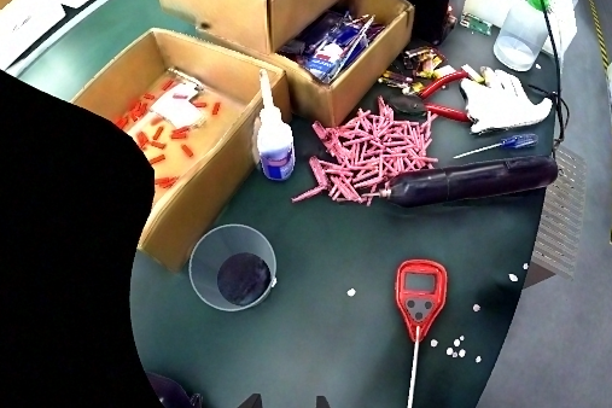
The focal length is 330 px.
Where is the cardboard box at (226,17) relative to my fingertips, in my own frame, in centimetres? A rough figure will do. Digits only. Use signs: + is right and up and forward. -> (-9, +23, +22)
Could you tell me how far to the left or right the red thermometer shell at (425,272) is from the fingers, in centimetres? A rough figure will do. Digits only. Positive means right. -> +10
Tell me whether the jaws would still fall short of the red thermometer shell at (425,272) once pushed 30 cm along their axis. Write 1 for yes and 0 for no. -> 0
